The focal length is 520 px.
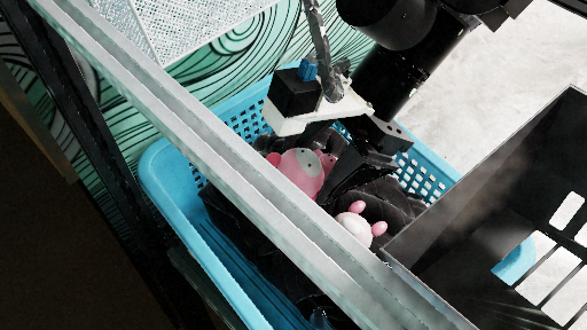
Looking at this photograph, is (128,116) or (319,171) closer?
(319,171)

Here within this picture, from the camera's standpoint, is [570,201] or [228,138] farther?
[570,201]

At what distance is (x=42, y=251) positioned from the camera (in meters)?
1.477

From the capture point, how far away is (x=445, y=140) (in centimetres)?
69.7

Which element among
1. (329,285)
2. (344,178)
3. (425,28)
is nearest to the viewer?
(329,285)

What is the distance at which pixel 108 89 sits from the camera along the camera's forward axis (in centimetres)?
49.8

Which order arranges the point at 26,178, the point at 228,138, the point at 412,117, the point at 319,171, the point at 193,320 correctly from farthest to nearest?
the point at 26,178 → the point at 193,320 → the point at 412,117 → the point at 319,171 → the point at 228,138

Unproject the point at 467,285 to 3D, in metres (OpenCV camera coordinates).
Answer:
(0.083, 0.058, 0.250)

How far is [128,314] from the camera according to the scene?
1.359 m

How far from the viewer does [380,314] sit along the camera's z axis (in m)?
0.176

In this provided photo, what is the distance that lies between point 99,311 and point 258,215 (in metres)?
1.319

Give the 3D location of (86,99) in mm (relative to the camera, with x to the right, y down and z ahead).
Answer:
(-176, -56, 443)

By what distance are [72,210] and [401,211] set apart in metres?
1.286

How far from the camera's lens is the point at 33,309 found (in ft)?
4.515

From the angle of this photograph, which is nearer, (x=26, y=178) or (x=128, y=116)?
(x=128, y=116)

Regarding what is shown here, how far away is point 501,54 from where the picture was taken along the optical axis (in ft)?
2.589

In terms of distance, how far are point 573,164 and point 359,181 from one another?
0.260 meters

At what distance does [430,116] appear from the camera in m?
0.722

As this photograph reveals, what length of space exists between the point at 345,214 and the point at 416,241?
285 millimetres

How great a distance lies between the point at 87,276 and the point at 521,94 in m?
1.194

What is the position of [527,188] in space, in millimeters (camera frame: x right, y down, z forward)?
(120, 12, 266)

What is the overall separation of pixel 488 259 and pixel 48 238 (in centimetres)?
148.9

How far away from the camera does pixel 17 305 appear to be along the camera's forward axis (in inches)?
54.54
